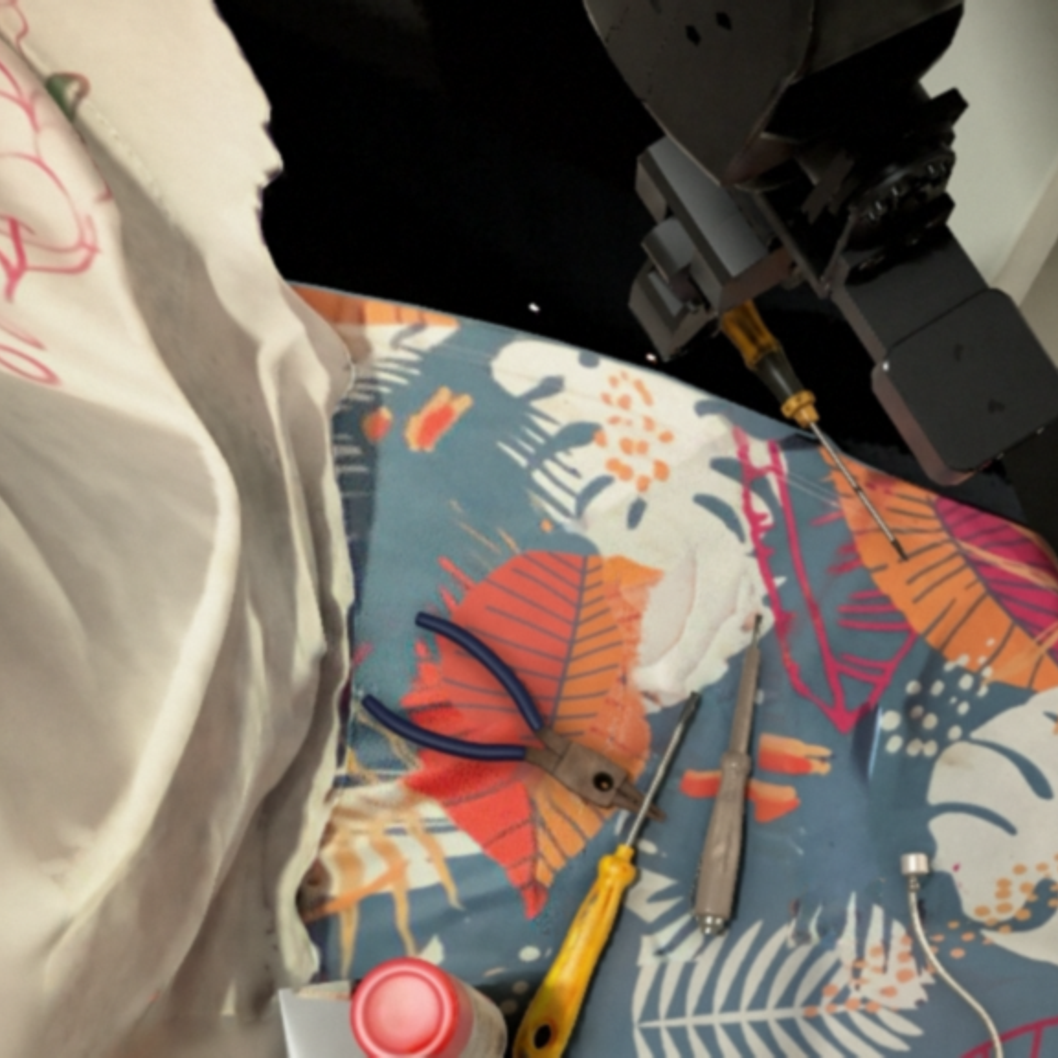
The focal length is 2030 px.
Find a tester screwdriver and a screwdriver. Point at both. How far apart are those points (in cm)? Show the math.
Tester screwdriver: pixel (728, 827), depth ≈ 80.4 cm
Screwdriver: pixel (744, 335), depth ≈ 86.5 cm
Gap in the image plane ≈ 20.1 cm
Depth gap = 86.5 − 80.4 = 6.1 cm
Straight-line distance = √(gap in the image plane² + depth gap²) = √(20.1² + 6.1²) = 21.0 cm
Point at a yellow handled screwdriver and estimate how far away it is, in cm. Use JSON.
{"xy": [572, 983], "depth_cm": 78.9}
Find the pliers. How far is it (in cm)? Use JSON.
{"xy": [586, 777], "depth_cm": 81.8}
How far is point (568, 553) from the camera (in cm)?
85.4
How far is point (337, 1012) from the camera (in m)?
0.796
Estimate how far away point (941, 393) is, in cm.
62.0
